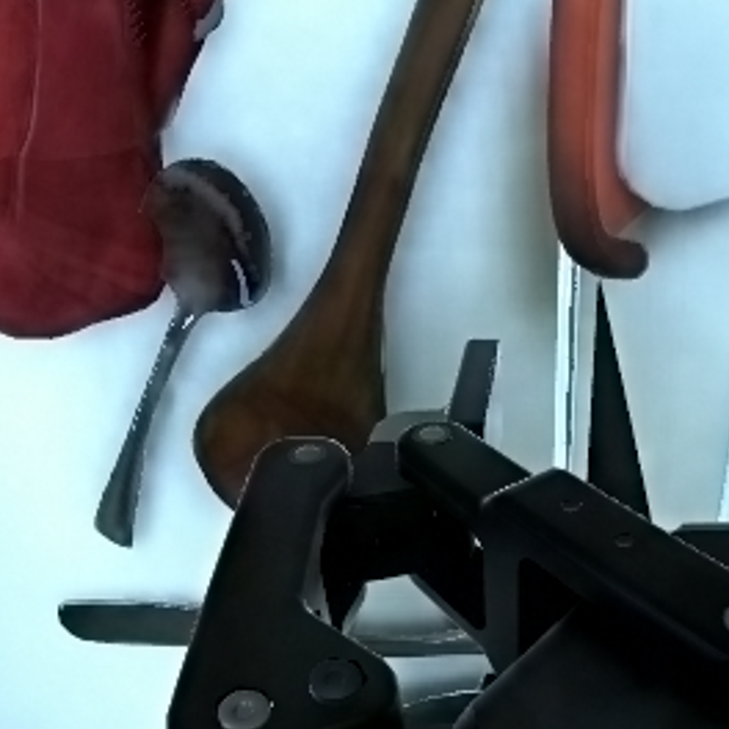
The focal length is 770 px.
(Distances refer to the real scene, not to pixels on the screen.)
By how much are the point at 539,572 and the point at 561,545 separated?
0.013m

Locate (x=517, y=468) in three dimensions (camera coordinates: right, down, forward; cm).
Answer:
(2.1, 1.4, 10.3)

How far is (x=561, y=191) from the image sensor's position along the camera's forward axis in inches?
5.36

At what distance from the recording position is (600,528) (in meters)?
0.083

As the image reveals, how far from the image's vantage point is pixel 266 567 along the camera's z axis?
9.0 centimetres

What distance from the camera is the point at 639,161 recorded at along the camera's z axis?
15.2cm

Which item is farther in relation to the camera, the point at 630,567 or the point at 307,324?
the point at 307,324

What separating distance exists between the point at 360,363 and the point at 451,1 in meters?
0.100

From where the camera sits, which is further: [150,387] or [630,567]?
[150,387]

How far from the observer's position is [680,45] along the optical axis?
146 millimetres

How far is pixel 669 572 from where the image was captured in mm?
74

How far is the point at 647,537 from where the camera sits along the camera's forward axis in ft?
0.263

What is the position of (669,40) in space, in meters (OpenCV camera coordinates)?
(0.062, -0.070, 0.144)

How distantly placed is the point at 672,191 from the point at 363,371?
9.9 centimetres

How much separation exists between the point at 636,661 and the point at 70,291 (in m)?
0.207

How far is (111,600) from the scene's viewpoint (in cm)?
30.2

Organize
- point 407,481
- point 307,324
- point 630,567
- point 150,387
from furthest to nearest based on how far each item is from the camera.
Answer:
point 150,387
point 307,324
point 407,481
point 630,567
